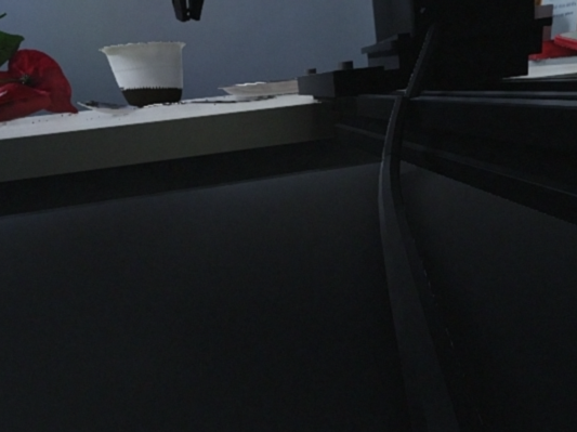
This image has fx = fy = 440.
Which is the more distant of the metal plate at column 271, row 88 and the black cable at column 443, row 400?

The metal plate is further.

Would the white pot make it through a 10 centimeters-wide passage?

Yes

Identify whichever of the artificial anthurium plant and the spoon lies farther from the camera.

the artificial anthurium plant

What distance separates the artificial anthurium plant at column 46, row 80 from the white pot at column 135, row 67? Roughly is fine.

Best guess: 13 centimeters.

